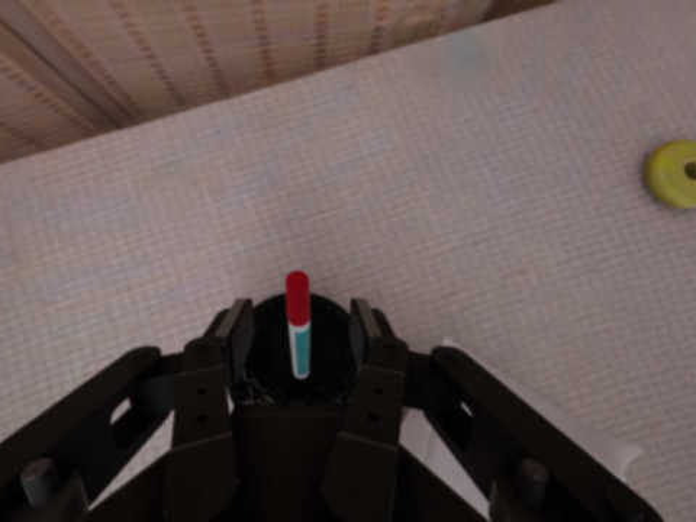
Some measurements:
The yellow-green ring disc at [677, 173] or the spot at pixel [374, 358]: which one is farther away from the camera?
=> The yellow-green ring disc at [677, 173]
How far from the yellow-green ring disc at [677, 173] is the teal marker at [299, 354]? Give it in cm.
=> 39.1 cm
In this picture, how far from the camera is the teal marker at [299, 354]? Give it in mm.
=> 223 mm
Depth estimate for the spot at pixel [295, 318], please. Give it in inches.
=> 7.1 in
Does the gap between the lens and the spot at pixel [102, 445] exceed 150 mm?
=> No
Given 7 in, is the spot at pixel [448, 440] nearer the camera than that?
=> Yes
